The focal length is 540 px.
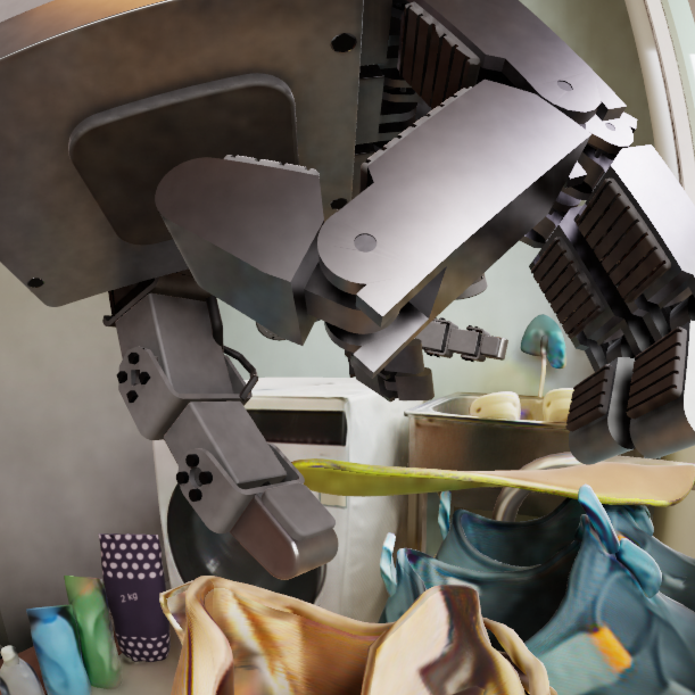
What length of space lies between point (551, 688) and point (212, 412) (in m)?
0.14

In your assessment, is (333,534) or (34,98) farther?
(333,534)

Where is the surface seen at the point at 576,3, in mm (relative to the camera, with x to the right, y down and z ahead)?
(760, -1186, 1472)

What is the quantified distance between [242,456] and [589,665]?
0.15 meters

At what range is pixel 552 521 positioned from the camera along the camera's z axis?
325 mm

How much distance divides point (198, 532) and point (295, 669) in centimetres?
118.0

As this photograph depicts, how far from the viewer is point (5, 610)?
4.436ft

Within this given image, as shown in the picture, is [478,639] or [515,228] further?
[478,639]

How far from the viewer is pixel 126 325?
6.85 inches

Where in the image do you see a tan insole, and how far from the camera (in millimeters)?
[622, 491], 258 millimeters

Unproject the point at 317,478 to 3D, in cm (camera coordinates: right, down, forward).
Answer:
(-1.5, 6.5, 26.1)

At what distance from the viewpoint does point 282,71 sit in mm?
107

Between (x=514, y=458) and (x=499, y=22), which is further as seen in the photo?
(x=514, y=458)

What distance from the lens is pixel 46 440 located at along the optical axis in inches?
62.56

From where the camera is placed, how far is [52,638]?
3.699 ft

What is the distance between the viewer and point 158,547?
1437 millimetres

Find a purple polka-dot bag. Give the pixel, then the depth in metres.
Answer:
(140,600), 1.400 metres

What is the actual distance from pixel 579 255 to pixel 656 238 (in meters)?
0.03

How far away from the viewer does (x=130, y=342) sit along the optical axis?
171 mm
